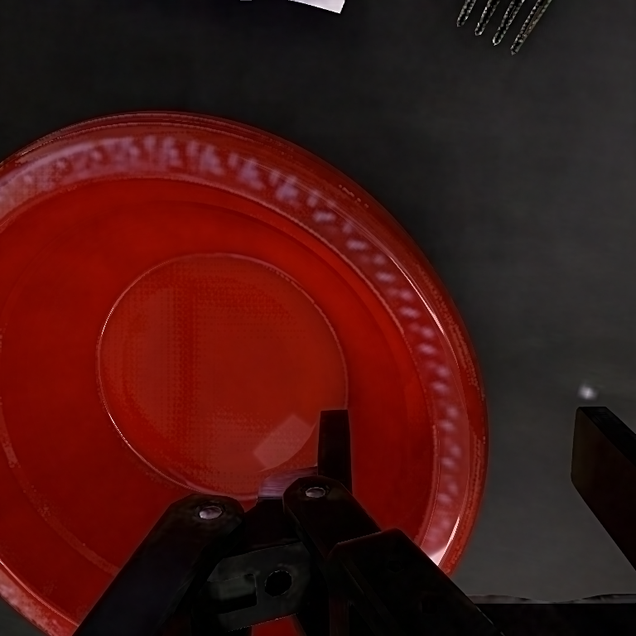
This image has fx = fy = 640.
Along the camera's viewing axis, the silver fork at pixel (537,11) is 17.5 cm out.
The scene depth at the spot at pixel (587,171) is 19.9 cm.
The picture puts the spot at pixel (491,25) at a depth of 19.2 cm.
